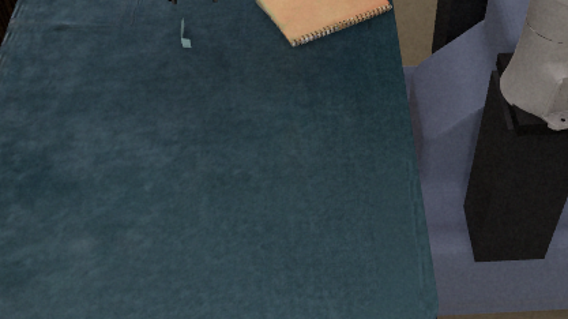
### So how far away from us is the beige notebook near (346, 2) in this picture?
a) 0.82 m b) 0.29 m c) 1.39 m d) 0.49 m
c)

### What's the range from the camera to the spot at pixel (537, 122)?
a) 1.14 m b) 2.50 m
a)

### Range to the spot at pixel (559, 156)?
a) 0.53 m b) 0.80 m c) 1.22 m
c)

### How far is the spot at pixel (559, 156) from the beige notebook near (346, 2)?
a) 0.84 m b) 0.48 m
b)

